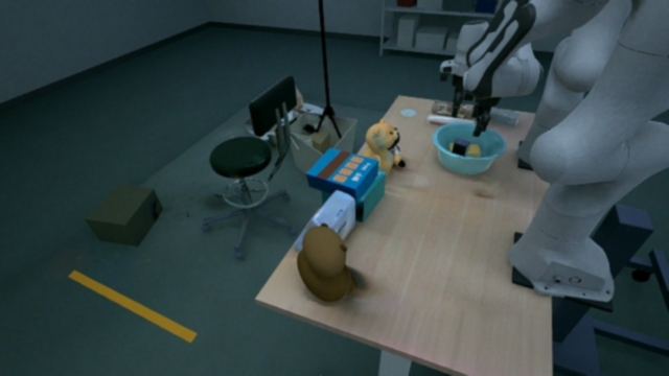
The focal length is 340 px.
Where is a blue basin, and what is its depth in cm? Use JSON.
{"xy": [450, 133], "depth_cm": 124.5}
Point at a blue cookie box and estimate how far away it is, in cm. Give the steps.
Pixel: (358, 178)
Edges: (315, 164), (371, 182)
Size in pixels = sqrt((371 - 315)^2 + (182 - 164)^2) = 59 px
Real size ≈ 17.2 cm
Depth = focal length * real size / size in pixels = 340 * 17.2 / 59 = 99.1 cm
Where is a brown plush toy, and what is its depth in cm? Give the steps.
Pixel: (330, 268)
Edges: (310, 228), (338, 299)
Size in pixels = sqrt((338 - 310)^2 + (299 - 228)^2) = 76 px
Real size ≈ 17.7 cm
Depth = focal length * real size / size in pixels = 340 * 17.7 / 76 = 79.2 cm
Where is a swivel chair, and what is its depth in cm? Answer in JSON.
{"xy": [241, 154], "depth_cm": 165.1}
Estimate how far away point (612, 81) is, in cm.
54.5
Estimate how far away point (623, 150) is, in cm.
58.6
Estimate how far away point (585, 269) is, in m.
0.748
